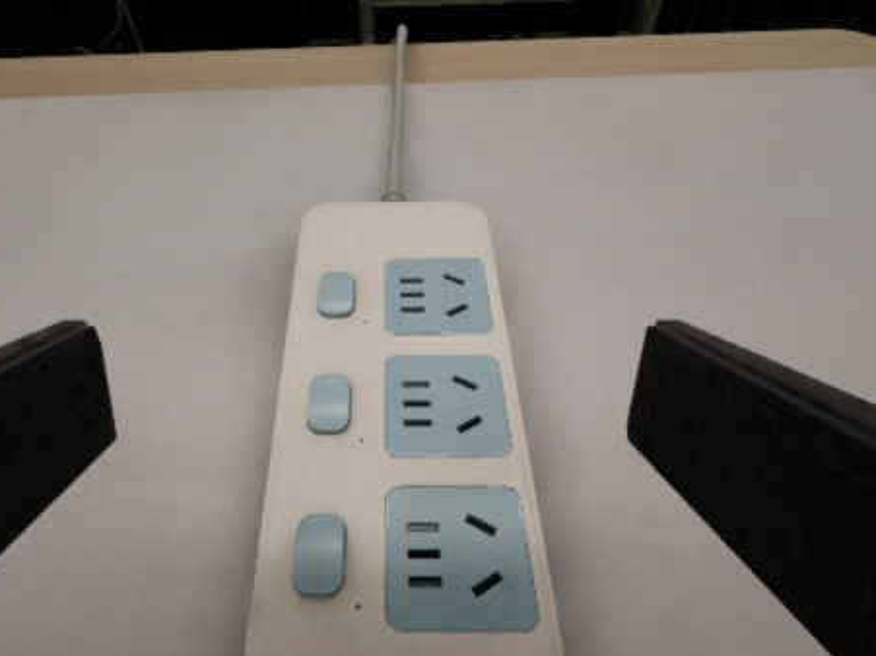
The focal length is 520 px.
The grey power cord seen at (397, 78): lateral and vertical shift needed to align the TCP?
Correction is 11 mm to the right and 87 mm up.

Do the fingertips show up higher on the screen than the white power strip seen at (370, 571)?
Yes.

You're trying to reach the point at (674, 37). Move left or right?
The answer is right.

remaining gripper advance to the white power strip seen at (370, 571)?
Around 9 mm to go.

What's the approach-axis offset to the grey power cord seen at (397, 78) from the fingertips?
244 mm in the pointing direction.

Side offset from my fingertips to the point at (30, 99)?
Close to 199 mm to the left.

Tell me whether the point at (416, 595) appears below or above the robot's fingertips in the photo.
In the photo, the point at (416, 595) is below the robot's fingertips.

